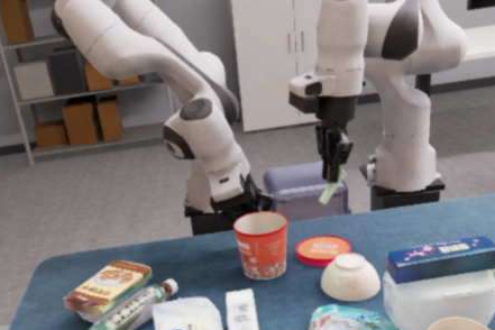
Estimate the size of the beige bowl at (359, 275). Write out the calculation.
Actual span ≈ 10.4 cm
Edges: (322, 277), (377, 277)
Span in pixels = 377 - 322 = 55 px
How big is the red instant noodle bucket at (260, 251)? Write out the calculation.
Actual span ≈ 14.6 cm
Edges: (260, 212), (260, 279)
Span in pixels = 279 - 212 = 67 px
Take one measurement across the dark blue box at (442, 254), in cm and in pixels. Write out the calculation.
Actual span ≈ 5.5 cm
Edges: (441, 242), (446, 275)
Span in pixels = sqrt((446 - 441)^2 + (275 - 242)^2) = 33 px
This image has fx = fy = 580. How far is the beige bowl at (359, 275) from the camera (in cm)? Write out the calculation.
Depth = focal length * actual span / span in pixels = 580 * 10.4 / 55 = 109.7 cm
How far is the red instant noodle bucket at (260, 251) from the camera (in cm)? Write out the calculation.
Depth = focal length * actual span / span in pixels = 580 * 14.6 / 67 = 126.4 cm
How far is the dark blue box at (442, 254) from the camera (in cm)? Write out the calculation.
Depth = focal length * actual span / span in pixels = 580 * 5.5 / 33 = 96.7 cm
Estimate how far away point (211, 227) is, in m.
1.551
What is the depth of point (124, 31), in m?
1.199
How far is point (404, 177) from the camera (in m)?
1.470
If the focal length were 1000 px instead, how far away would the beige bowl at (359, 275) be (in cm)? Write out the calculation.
Depth = focal length * actual span / span in pixels = 1000 * 10.4 / 55 = 189.1 cm
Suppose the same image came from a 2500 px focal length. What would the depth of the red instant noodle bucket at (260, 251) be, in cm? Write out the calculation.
Depth = focal length * actual span / span in pixels = 2500 * 14.6 / 67 = 544.8 cm
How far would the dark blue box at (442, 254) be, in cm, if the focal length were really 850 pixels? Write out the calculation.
Depth = focal length * actual span / span in pixels = 850 * 5.5 / 33 = 141.7 cm
